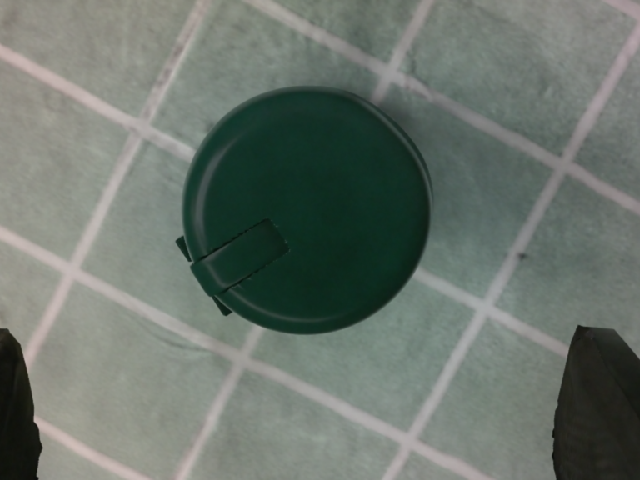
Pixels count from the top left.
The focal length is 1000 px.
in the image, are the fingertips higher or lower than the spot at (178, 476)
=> The fingertips are higher in the image.
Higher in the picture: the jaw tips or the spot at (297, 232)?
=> In the picture, the spot at (297, 232) appears higher than the jaw tips.
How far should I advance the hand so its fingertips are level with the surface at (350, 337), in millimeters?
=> 92 millimeters ahead.
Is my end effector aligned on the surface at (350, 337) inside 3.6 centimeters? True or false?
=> false
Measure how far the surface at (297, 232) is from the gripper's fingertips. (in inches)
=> The surface at (297, 232) is 0.8 inches away.
